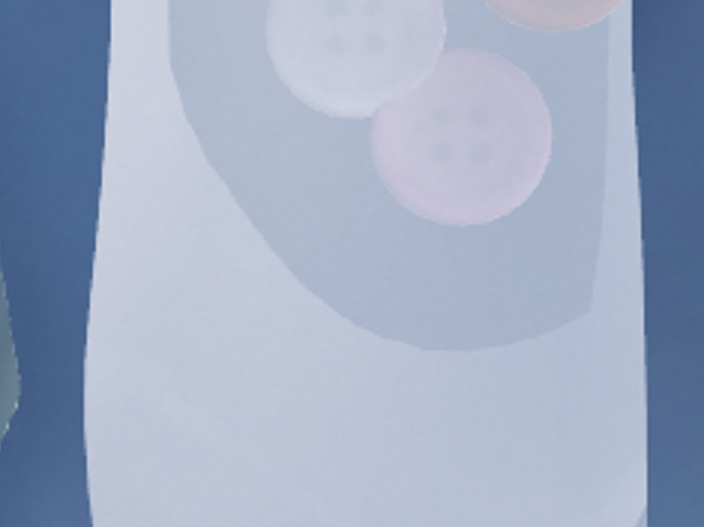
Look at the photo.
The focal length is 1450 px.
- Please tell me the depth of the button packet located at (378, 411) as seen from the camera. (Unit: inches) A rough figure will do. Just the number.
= 4
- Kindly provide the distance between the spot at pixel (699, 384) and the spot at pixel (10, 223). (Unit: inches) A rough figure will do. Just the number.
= 2
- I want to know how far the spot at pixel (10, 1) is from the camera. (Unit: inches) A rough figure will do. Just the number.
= 5
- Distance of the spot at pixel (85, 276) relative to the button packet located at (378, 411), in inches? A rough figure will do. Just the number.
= 1
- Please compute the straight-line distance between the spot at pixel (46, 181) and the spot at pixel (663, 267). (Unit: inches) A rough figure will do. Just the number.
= 2
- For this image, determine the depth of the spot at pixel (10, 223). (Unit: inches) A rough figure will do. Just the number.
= 5
